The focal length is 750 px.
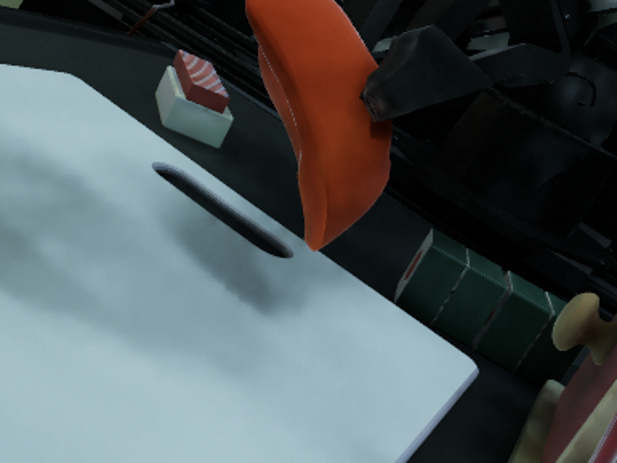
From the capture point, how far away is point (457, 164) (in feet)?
1.951

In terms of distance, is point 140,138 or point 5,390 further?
point 140,138

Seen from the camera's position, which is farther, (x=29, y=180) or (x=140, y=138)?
(x=140, y=138)

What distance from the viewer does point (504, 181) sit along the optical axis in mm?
568

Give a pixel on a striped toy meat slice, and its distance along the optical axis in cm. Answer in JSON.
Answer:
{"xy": [213, 95], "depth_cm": 44.0}

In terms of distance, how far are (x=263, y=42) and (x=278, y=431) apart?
113mm

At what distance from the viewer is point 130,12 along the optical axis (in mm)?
719

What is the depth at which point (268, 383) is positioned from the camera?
235mm

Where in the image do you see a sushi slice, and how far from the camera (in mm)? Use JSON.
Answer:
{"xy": [487, 277], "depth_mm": 354}

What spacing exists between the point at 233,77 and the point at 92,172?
0.381m

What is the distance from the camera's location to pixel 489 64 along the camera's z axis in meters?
0.241

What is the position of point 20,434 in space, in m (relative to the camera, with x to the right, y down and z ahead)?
(-0.063, 0.044, 0.166)

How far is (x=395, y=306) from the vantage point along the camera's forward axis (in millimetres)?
352

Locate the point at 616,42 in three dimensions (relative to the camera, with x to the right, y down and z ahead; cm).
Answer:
(24.0, -14.7, 57.0)

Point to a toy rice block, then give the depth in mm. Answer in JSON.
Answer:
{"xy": [196, 125], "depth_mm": 447}

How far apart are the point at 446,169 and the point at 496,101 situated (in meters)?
0.067

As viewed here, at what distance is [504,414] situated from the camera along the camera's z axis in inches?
12.46

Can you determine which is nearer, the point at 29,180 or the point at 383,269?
the point at 29,180

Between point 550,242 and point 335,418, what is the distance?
1.160 ft

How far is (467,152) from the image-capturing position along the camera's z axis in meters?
0.588

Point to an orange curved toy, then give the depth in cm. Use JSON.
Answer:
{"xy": [332, 55], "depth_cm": 22.1}
